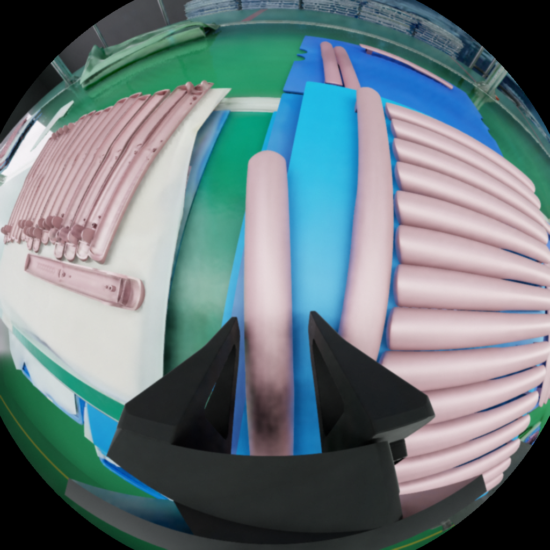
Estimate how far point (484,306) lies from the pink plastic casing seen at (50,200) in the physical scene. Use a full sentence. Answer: distance from the pink plastic casing seen at (50,200) to point (484,306) is roughly 527 mm
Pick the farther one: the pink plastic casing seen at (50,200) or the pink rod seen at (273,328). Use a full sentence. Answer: Of the pink plastic casing seen at (50,200) and the pink rod seen at (273,328), the more distant from the viewpoint is the pink plastic casing.
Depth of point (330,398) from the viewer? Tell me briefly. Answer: Looking through the camera, point (330,398) is about 85 mm away.
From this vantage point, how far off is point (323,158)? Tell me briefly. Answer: The camera sees point (323,158) at a depth of 144 mm.
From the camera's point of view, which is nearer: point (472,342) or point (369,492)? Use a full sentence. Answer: From the camera's viewpoint, the closer of point (472,342) and point (369,492) is point (369,492).
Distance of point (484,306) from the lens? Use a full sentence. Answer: Relative to the camera, point (484,306) sits at a depth of 108 mm.
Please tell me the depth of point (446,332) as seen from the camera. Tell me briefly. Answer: Point (446,332) is at a depth of 106 mm.
